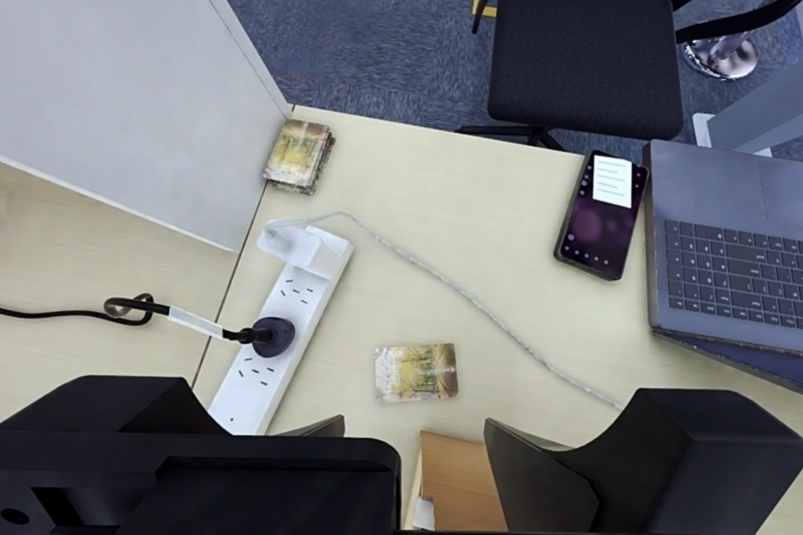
Depth-wise, along the approach, the point at x=691, y=255 lies in front of the fingers by 189 millimeters.
The black phone at pixel x=605, y=179 lies to the gripper's right.
Relative to the jaws, the side-to-side position of the light grey cable at pixel x=580, y=386 is 170 millimeters to the right.
The white charger at pixel x=292, y=241 is positioned to the gripper's left.
Moving straight along its axis, the tool tip reaches the level of the black phone at pixel x=605, y=179 after 244 millimeters.
The left/right displacement of the card at pixel x=393, y=373 relative to the tool tip is 28 millimeters to the left.
From the fingertips, the distance to the black plug at pixel x=272, y=342 comes to 170 millimeters.
